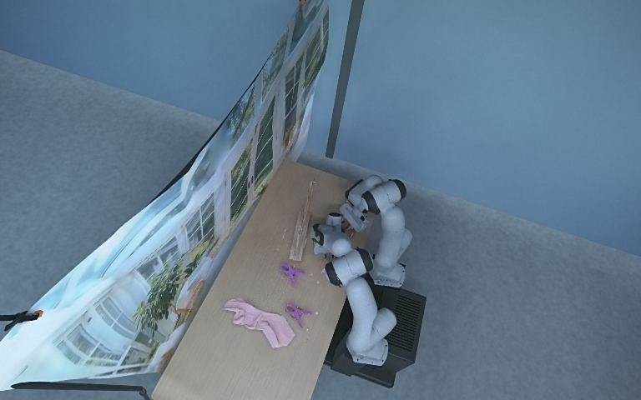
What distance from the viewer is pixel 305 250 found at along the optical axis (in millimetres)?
2296

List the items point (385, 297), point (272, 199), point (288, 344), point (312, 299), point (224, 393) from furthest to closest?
1. point (272, 199)
2. point (385, 297)
3. point (312, 299)
4. point (288, 344)
5. point (224, 393)

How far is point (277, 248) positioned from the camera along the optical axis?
89.95 inches

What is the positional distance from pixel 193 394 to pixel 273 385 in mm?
384

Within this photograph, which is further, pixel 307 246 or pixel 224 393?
pixel 307 246

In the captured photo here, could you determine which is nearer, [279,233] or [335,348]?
[279,233]

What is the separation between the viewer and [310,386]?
6.285 ft

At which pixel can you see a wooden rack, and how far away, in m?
[295, 255], 2.258 m

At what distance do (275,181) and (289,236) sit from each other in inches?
16.29

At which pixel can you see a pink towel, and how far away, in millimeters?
[244,316], 2049 millimeters

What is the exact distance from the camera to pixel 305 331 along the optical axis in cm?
205.2

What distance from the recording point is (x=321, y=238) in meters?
1.859

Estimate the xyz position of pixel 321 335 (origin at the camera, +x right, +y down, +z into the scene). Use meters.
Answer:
(0.007, 0.726, 2.049)

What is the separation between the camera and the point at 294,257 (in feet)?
7.387

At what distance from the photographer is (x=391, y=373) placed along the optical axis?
248.4cm

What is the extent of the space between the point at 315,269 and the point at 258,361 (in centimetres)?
58.0

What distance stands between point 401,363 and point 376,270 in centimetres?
56.2

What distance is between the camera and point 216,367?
1921 mm

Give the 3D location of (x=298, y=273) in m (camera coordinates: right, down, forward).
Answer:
(-0.128, 0.427, 2.213)
